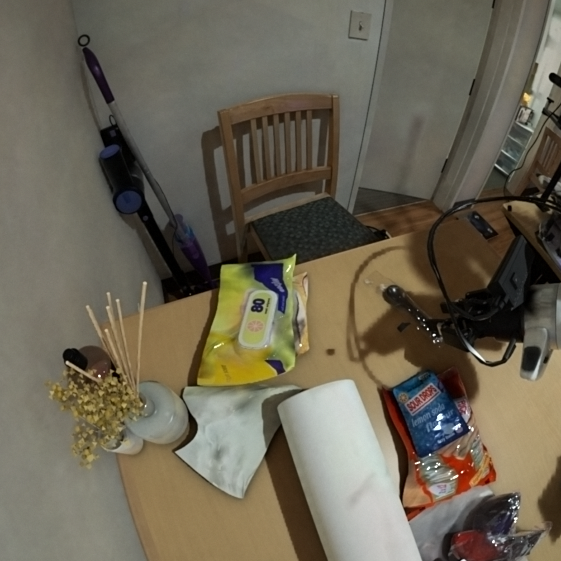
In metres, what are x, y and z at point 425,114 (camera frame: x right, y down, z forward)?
(0.908, -1.036, 1.466)

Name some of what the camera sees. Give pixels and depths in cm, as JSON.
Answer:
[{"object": "vacuum cleaner", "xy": [120, 179], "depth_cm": 71.5}, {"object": "wooden chair", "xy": [307, 219], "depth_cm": 106.3}, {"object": "black plastic spoon", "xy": [380, 283], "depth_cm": 52.3}, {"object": "yellow wipes pack", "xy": [245, 318], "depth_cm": 41.9}, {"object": "white paper towel roll", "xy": [324, 421], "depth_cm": 28.9}, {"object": "diffuser reeds", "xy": [114, 328], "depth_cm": 20.9}]

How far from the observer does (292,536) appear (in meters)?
0.28

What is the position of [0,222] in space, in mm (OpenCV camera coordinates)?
(-318, -66, 219)

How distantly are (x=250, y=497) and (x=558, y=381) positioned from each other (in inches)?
25.00

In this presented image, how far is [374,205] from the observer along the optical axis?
1.91 metres

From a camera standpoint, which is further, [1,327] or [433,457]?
[433,457]

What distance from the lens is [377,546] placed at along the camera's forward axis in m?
0.20

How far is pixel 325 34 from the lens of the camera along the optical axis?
0.76 metres

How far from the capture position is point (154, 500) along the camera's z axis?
29.7 centimetres

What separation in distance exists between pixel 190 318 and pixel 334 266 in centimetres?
28.3

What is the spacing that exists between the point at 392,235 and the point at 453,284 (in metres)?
1.28

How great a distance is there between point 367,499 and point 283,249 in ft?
2.69

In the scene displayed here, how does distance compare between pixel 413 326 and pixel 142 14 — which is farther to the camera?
pixel 142 14

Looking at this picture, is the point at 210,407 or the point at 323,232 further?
the point at 323,232

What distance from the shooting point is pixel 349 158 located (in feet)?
3.97

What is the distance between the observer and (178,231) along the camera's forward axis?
1.04m

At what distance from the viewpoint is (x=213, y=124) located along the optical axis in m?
0.91
